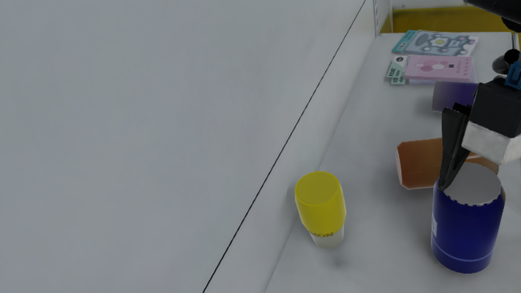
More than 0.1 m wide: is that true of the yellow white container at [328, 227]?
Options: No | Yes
No
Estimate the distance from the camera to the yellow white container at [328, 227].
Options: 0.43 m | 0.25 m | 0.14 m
0.43 m
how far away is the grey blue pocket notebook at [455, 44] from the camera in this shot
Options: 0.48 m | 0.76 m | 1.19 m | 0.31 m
0.76 m
